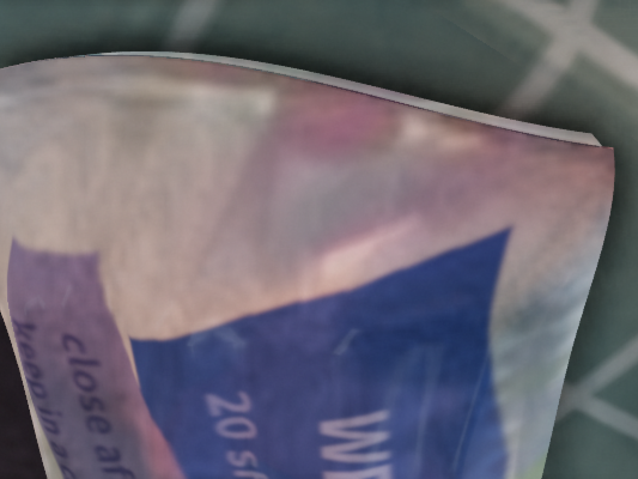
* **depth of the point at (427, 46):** 0.099 meters
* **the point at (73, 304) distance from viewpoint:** 0.098 meters
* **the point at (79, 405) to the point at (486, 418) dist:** 0.052 meters
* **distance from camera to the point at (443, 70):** 0.101 meters
